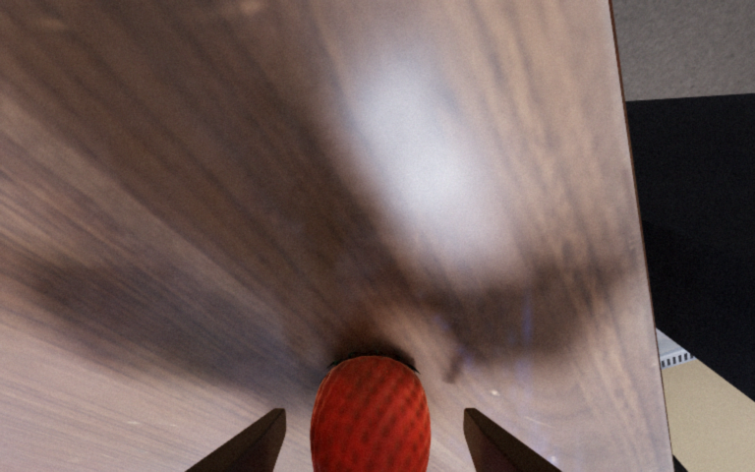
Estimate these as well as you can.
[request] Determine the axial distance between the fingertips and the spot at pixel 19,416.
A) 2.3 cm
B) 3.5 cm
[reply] A
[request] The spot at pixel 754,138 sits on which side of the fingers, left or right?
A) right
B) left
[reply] A
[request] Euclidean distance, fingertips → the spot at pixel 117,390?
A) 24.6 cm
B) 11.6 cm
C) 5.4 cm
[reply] B
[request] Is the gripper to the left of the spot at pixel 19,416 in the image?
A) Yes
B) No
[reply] B
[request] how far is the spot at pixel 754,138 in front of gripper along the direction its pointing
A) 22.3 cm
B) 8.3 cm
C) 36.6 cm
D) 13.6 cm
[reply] B
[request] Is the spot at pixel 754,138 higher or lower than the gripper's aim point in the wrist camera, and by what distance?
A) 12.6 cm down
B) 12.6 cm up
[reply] B
